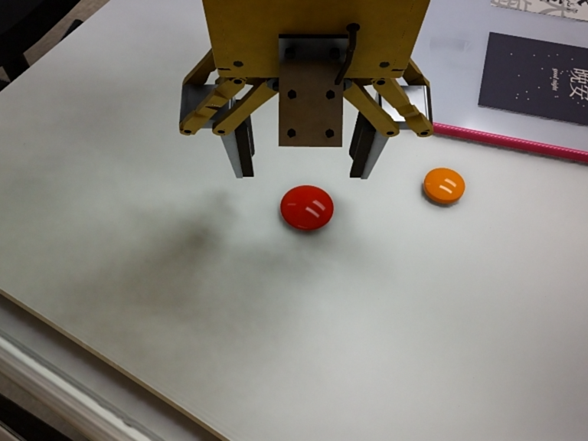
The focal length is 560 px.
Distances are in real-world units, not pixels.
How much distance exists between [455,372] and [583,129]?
0.764 ft

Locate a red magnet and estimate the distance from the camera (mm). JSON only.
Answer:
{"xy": [310, 205], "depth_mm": 406}

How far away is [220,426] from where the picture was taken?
33.4 centimetres

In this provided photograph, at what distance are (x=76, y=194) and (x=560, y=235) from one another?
35.6 centimetres

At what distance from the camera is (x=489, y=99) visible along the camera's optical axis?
466mm

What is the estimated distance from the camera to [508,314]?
0.38m

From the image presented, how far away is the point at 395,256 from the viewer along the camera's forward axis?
39.7 centimetres

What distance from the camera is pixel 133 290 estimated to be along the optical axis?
380 millimetres

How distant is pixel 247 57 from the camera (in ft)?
0.77

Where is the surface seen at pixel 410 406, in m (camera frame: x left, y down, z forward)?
(-0.070, 0.112, 0.342)

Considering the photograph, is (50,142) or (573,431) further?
(50,142)

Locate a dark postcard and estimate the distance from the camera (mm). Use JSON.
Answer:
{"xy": [507, 66], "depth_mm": 488}

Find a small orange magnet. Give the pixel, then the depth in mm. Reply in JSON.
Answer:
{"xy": [434, 184], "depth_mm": 418}

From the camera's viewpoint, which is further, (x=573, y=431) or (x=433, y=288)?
(x=433, y=288)

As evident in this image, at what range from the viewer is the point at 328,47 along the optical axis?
8.84 inches

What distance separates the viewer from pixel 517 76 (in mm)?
482

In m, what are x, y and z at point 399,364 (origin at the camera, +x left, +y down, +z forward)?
(-0.066, 0.090, 0.356)

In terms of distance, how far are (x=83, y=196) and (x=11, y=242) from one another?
0.06 m

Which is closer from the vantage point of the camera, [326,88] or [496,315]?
[326,88]

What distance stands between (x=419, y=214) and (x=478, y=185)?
5.5cm
